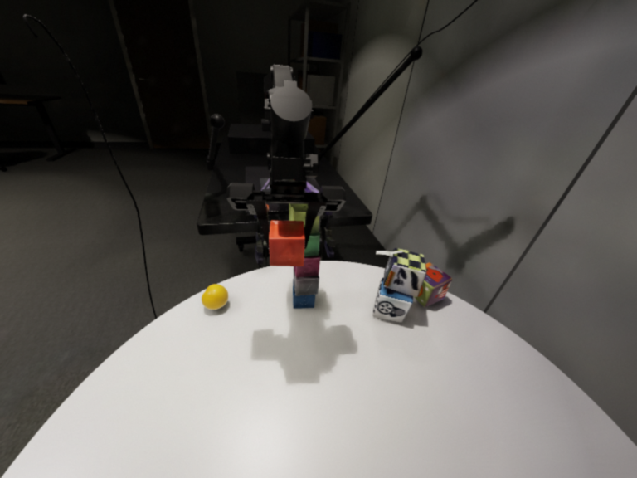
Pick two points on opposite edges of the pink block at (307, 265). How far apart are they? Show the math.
Physical size ≈ 5.8 cm
Endpoints: (294, 268), (320, 264)
Size in the image = √((320 - 294)² + (268 - 264)²) = 26 px
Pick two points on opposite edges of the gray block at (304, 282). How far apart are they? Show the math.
Physical size ≈ 6.2 cm
Endpoints: (293, 282), (319, 282)
Size in the image = 319 - 293 = 26 px
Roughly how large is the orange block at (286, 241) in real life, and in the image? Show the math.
Physical size ≈ 7.4 cm
Endpoints: (286, 220), (286, 266)
Size in the image = 266 - 220 = 46 px
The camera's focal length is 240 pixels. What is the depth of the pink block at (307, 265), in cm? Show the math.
Depth = focal length · physical size / size in the image = 240 · 5.8 / 26 = 53.5 cm
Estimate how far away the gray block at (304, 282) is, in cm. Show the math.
Depth = focal length · physical size / size in the image = 240 · 6.2 / 26 = 57.2 cm
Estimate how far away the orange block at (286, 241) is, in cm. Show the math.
Depth = focal length · physical size / size in the image = 240 · 7.4 / 46 = 38.6 cm
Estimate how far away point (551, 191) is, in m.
0.917
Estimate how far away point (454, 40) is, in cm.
129.0
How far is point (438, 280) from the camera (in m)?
0.629
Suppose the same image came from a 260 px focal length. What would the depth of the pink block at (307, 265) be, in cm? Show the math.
Depth = focal length · physical size / size in the image = 260 · 5.8 / 26 = 58.0 cm
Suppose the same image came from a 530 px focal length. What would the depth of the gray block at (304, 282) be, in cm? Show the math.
Depth = focal length · physical size / size in the image = 530 · 6.2 / 26 = 126.4 cm
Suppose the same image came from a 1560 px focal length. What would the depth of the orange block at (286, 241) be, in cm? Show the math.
Depth = focal length · physical size / size in the image = 1560 · 7.4 / 46 = 251.0 cm
